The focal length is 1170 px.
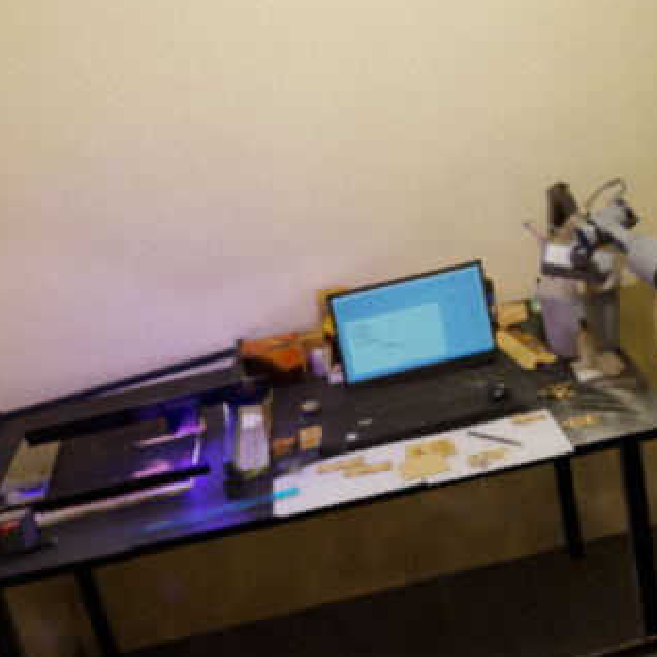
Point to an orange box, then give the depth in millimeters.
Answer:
(275, 352), 2813 millimeters

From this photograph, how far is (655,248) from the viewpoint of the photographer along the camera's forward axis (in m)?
1.982

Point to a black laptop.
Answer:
(381,335)

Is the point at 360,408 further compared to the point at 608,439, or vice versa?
the point at 360,408

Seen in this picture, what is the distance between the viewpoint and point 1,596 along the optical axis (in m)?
2.342

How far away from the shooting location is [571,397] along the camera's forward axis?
2.471 meters

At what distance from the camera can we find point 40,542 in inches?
93.31

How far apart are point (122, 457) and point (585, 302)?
1.085m

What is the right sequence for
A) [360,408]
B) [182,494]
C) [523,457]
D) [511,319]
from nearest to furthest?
[523,457] → [182,494] → [360,408] → [511,319]

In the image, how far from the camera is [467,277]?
2.660 m

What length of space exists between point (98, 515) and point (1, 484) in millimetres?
356

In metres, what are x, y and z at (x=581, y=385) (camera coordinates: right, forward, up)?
(0.550, 2.516, -0.124)

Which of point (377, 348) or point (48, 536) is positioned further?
point (377, 348)

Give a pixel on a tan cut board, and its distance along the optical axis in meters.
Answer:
(513, 343), 2.787 meters

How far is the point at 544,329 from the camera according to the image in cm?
280.6

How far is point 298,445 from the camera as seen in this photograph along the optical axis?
253.4 centimetres

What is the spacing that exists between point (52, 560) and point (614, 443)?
3.677ft

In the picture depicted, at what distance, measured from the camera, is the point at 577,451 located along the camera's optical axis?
227.9 cm

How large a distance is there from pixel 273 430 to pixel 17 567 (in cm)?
62.9

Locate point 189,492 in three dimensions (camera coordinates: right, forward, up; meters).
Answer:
(-0.288, 2.434, -0.340)
